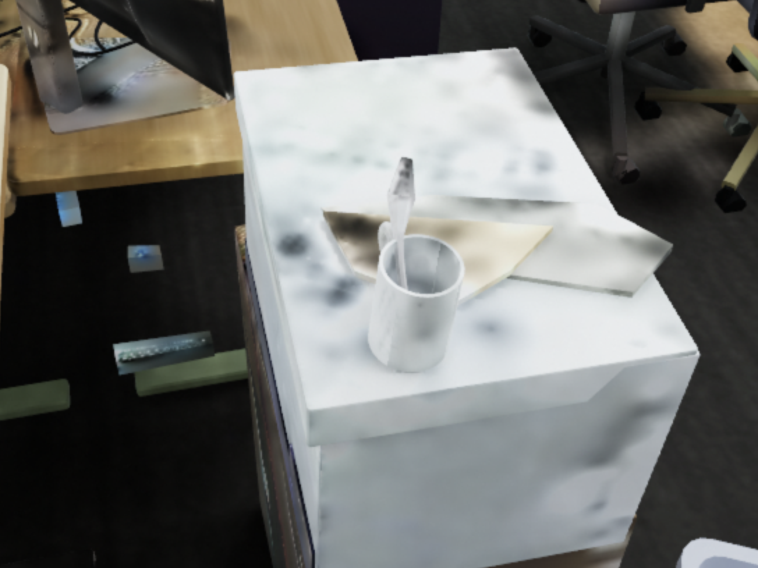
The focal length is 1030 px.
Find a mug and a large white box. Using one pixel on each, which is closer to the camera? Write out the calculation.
Mug: at (403, 337), depth ≈ 80.5 cm
Large white box: at (374, 103), depth ≈ 111.2 cm
Depths: 80.5 < 111.2
Closer: mug
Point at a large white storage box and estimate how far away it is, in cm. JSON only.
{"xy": [503, 490], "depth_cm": 94.9}
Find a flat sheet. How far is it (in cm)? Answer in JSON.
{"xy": [605, 256], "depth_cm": 93.5}
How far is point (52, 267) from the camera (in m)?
2.299
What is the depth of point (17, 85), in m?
1.509
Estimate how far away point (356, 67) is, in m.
1.164
